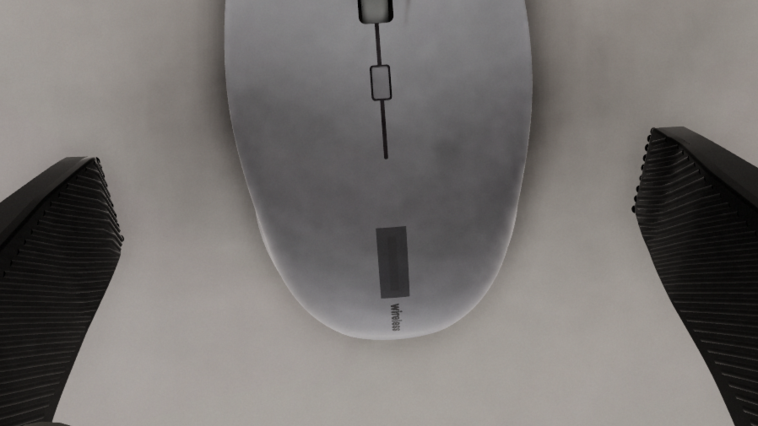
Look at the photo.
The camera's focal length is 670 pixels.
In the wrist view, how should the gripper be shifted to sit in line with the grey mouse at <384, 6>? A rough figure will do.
I'd say 0 inches to the right and 1 inch up.
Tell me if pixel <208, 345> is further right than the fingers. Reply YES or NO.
NO
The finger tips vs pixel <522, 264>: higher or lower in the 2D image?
In the 2D image, the finger tips appear higher than pixel <522, 264>.
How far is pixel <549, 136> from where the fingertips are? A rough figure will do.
Looks like 2 inches.
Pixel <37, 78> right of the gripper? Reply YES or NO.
NO
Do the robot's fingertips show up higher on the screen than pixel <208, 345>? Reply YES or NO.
YES.
